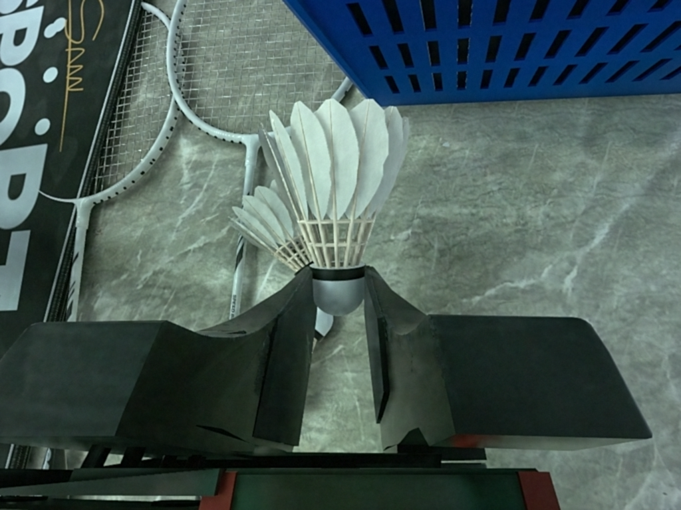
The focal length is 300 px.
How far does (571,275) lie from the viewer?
0.712ft

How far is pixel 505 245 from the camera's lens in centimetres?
22.9

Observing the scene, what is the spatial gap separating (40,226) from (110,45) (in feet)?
0.677

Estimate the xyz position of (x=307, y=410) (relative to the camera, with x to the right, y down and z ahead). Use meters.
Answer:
(-0.025, 0.120, 0.234)

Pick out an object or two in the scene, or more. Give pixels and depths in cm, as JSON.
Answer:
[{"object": "badminton racket", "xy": [181, 4], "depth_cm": 31.3}, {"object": "white shuttlecock", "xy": [322, 182], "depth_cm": 11.5}, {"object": "blue basket", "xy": [334, 37], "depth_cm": 18.2}]

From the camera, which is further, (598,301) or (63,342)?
(598,301)

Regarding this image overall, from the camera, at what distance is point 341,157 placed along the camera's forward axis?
0.112 metres

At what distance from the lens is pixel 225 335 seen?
2.57 inches

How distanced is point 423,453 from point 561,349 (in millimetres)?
51

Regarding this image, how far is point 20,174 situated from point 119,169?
0.345ft

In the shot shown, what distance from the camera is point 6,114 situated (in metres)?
0.339

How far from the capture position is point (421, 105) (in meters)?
0.264

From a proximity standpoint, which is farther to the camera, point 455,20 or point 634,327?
point 634,327

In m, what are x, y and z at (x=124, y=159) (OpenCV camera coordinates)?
(-0.225, -0.100, 0.316)

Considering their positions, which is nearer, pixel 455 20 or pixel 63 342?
pixel 63 342

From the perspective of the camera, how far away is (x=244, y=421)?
65mm

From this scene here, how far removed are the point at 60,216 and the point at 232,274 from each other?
0.189 m

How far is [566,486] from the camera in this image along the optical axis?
0.195 m
